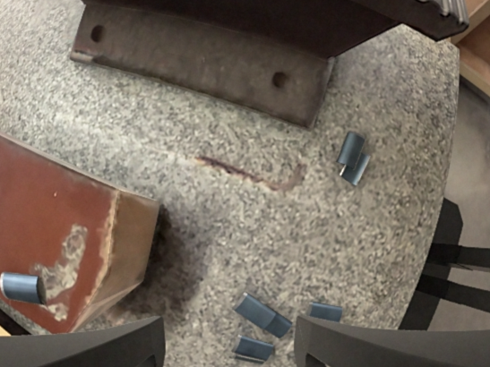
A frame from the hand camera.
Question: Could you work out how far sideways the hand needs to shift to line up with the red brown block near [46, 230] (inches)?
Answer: It's 3.1 inches to the left.

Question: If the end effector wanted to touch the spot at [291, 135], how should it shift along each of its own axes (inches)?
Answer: It's 1.6 inches to the right, 3.0 inches up and 3.8 inches forward.

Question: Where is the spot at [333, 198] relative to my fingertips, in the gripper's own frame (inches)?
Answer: The fingertips will meet the spot at [333, 198] after a gripper-frame move of 2.6 inches to the right, 1.4 inches up and 3.5 inches forward.

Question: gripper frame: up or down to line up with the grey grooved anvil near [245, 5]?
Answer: Go up.

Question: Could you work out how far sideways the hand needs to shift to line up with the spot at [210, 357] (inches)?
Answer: It's 0.4 inches to the left.

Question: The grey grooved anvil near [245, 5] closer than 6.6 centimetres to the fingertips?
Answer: No

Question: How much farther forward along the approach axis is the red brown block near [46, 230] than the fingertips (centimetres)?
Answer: 2.3 centimetres.

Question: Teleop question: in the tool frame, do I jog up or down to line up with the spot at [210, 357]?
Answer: In the gripper's own frame, the vertical direction toward the spot at [210, 357] is down.

